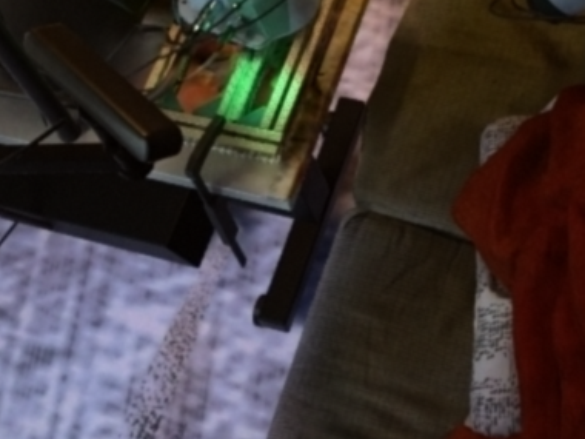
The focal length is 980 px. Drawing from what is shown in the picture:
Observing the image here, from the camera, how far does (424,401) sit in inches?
62.65

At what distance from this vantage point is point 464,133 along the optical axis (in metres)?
1.771

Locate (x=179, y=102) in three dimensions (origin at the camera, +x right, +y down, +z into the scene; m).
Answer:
(-0.170, -0.176, 1.519)

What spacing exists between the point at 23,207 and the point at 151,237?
0.309 m

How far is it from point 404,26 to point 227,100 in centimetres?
53.7

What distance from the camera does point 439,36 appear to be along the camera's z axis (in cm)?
187.1

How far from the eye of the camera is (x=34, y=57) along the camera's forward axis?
0.859m

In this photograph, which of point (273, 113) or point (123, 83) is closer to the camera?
point (123, 83)

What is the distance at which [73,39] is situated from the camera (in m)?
0.861

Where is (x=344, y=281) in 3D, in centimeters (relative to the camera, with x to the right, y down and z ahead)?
(9.0, 10.7, 169.7)

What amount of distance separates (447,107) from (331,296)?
41.7 centimetres

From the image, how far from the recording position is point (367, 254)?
67.40 inches

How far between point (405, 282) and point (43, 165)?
882mm

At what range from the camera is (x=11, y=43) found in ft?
4.473

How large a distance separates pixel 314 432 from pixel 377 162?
0.499m

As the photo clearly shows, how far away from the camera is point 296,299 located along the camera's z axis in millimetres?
2124

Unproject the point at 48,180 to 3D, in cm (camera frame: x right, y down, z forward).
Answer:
(-53.6, -8.3, 222.8)

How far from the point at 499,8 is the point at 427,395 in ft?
2.523

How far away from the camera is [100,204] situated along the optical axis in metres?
2.177
